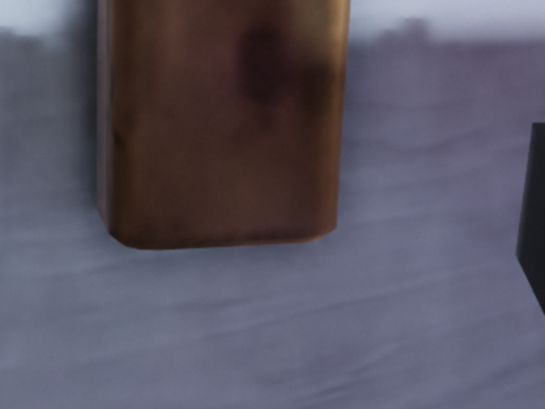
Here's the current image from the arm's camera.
closest between the surface at 80,332 and the surface at 106,156 = The surface at 106,156.
closest between the knife located at 192,139 and the surface at 144,323 = The knife located at 192,139.
closest between the surface at 520,178 and the surface at 537,131 = The surface at 537,131.
the surface at 369,0 depth (from camera) = 15.4 cm.
Distance (the surface at 537,131, the knife located at 192,139) = 5.6 cm.
lens-to-surface at 400,75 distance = 15.8 cm.
